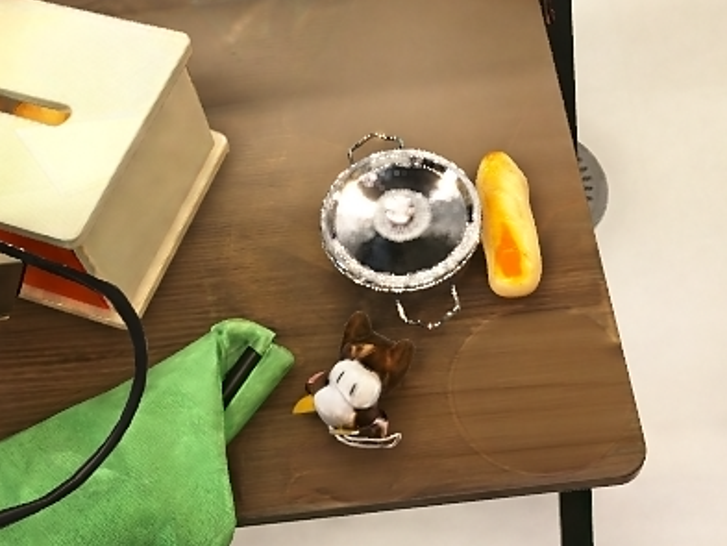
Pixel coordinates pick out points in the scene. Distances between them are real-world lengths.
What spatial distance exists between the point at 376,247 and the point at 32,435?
0.226m

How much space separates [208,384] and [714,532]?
87.5 centimetres

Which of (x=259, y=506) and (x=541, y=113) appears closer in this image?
(x=259, y=506)

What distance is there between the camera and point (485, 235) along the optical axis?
64.8 centimetres

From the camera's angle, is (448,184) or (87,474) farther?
(448,184)

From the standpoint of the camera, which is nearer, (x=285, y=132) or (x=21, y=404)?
(x=21, y=404)

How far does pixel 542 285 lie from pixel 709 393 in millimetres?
791

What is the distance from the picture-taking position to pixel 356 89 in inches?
28.84

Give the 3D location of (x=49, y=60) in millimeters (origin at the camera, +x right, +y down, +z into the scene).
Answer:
(-187, -127, 623)

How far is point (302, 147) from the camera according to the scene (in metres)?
0.712

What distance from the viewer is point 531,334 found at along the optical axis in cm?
62.8

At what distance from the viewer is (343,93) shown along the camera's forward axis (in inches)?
28.82

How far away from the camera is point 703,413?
1.335 meters

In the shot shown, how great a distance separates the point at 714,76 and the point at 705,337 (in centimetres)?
44.4

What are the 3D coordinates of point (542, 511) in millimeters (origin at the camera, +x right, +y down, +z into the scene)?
(218, 288, 1292)

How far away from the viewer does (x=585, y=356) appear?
61.8cm

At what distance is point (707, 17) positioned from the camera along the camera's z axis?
164.9 centimetres
